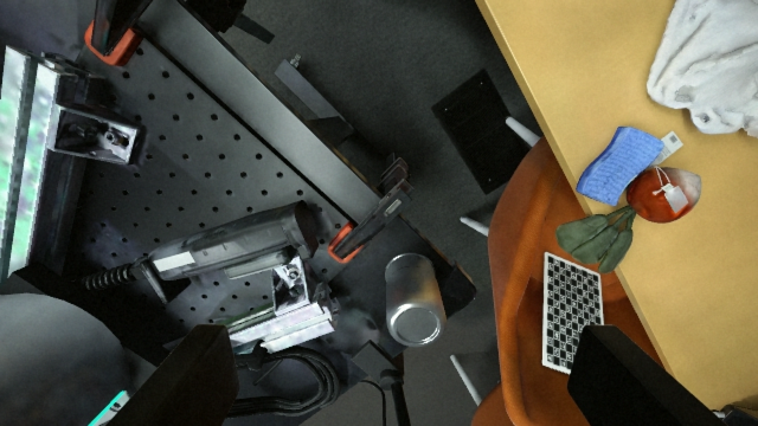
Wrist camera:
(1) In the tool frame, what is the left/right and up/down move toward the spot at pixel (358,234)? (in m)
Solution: To center the spot at pixel (358,234) on the tool axis, the gripper moves 0.026 m to the left and 0.048 m down.
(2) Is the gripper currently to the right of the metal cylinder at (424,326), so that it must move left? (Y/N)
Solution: N
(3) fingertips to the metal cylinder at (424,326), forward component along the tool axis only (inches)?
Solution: About 5.4 in, forward only.
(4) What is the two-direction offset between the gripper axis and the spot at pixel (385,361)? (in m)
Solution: It's 0.002 m to the right and 0.240 m down in the gripper's frame.
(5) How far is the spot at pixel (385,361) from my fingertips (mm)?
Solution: About 323 mm straight-line.
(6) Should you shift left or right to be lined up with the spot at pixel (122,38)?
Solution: left
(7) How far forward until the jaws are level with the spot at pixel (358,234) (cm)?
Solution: Around 17.8 cm forward.
